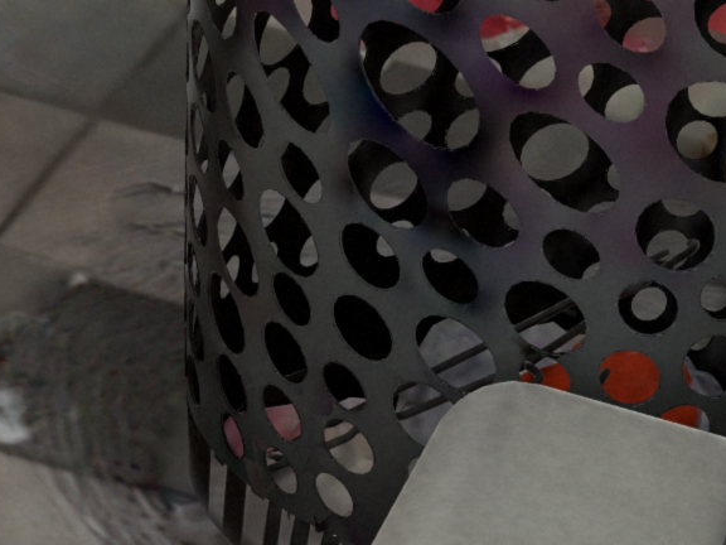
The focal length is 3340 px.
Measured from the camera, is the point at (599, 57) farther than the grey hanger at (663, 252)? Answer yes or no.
No.

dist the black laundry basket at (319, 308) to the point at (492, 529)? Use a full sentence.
The black laundry basket at (319, 308) and the point at (492, 529) are 0.22m apart.

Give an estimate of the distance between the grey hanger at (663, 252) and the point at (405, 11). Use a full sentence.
The segment joining the grey hanger at (663, 252) and the point at (405, 11) has a length of 0.36m.

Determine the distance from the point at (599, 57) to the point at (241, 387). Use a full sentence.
In the real scene, the point at (599, 57) and the point at (241, 387) are separated by 0.43m, point to point.

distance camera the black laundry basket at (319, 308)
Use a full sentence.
In this image, the depth of the black laundry basket at (319, 308) is roughly 1.52m.

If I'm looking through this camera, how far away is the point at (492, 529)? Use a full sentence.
Looking through the camera, the point at (492, 529) is about 1.33m away.

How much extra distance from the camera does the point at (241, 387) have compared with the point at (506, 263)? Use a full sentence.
From the camera, the point at (241, 387) is more distant than the point at (506, 263) by 0.30m.

